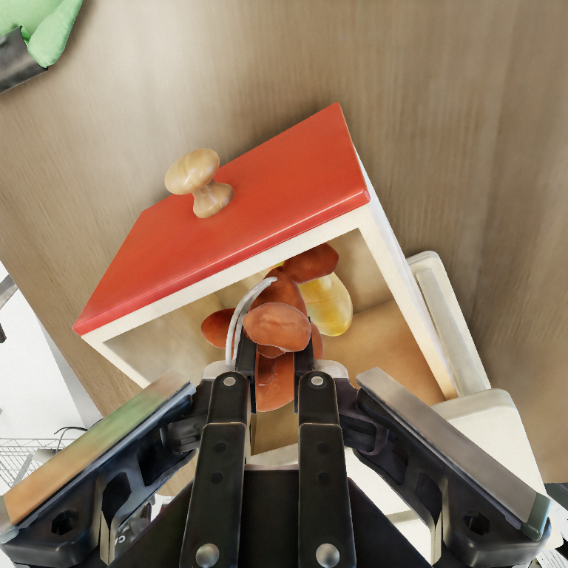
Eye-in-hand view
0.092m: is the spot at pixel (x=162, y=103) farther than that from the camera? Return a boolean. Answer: True
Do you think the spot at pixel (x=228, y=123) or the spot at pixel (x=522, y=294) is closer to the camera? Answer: The spot at pixel (x=228, y=123).
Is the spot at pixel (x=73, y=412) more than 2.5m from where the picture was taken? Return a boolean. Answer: False
